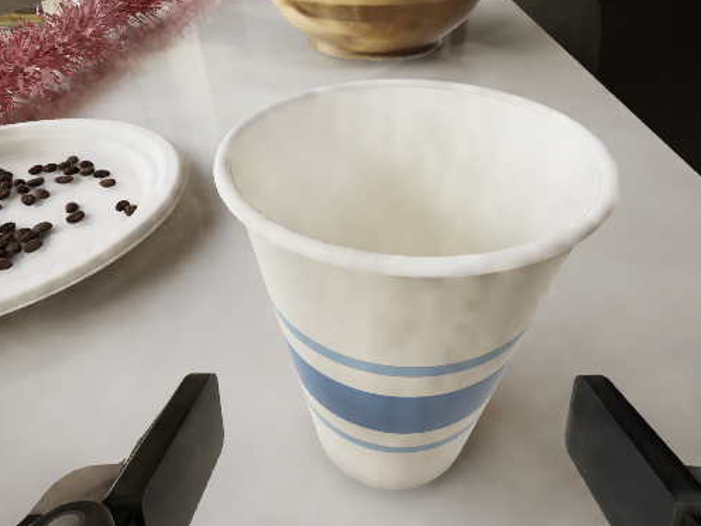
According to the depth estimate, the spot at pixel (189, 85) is 466 mm from the camera.
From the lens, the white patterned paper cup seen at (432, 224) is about 159 mm away.
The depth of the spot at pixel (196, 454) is 98 mm.
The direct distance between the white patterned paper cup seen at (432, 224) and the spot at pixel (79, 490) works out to 121 mm.
